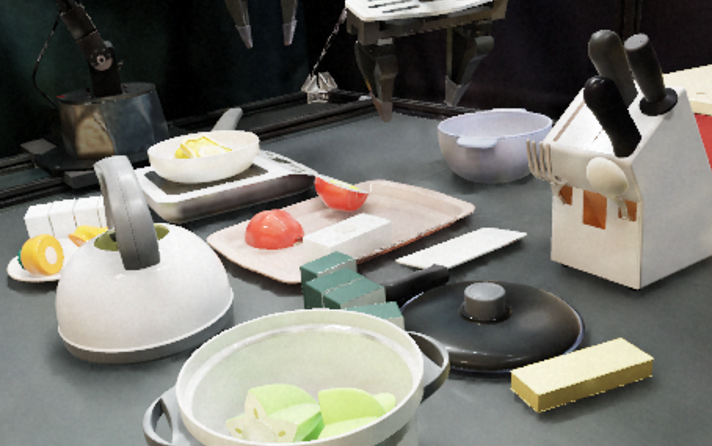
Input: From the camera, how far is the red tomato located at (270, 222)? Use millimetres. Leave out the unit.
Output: 621
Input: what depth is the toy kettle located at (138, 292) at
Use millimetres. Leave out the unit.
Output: 444
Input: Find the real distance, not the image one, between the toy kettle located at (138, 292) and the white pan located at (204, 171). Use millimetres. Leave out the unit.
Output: 270
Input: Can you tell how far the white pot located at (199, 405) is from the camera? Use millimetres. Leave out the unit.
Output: 339
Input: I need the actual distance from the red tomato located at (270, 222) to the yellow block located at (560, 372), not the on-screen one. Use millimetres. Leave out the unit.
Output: 312
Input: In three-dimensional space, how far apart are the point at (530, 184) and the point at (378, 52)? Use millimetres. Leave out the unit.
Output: 222
